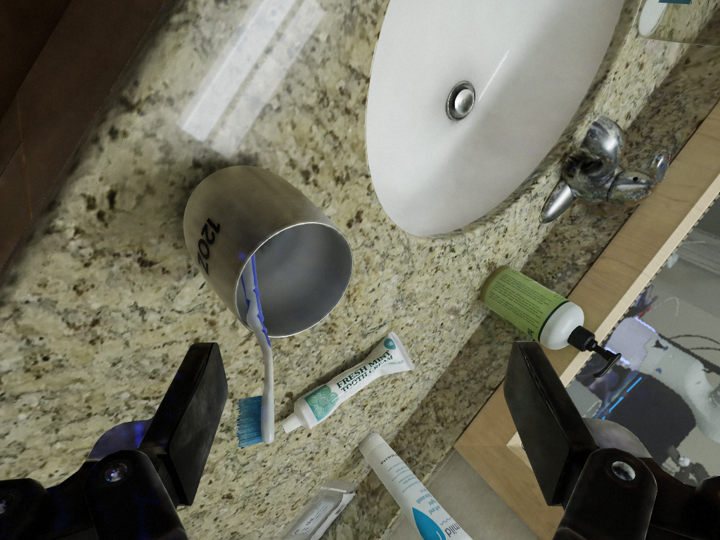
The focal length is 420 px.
> Of the two, the silver metal cup at column 306, row 242 and the clear flat plastic packet at column 301, row 527, which one is farther back?
A. the clear flat plastic packet
B. the silver metal cup
A. the clear flat plastic packet
> Camera-to-green soap pump bottle at column 553, row 317 range?
A. 24.4 cm
B. 52.7 cm
B. 52.7 cm
> Looking at this photo, what's the depth of the metal tap at column 599, row 152?
A. 46.6 cm
B. 21.7 cm
C. 100.0 cm
A. 46.6 cm
> Can you tell how far the spot at column 436, row 88 is from the camera?
A. 58.3 cm
B. 88.5 cm
A. 58.3 cm
> what is distance of the spot at column 184, row 311 to the camera
A. 34.2 cm
B. 72.2 cm
C. 323.1 cm
D. 152.8 cm
A. 34.2 cm
> The spot at column 473, row 406 vs the spot at column 230, row 467: is the first one nearer the camera?
A. No
B. Yes
A. No
> What depth would a depth sensor at the camera report for the spot at column 543, row 220?
A. 59.8 cm
B. 27.3 cm
C. 131.3 cm
D. 288.1 cm
A. 59.8 cm
> Distance from camera to the spot at column 78, row 48: does it exceed 28 cm?
A. Yes
B. No
A. Yes
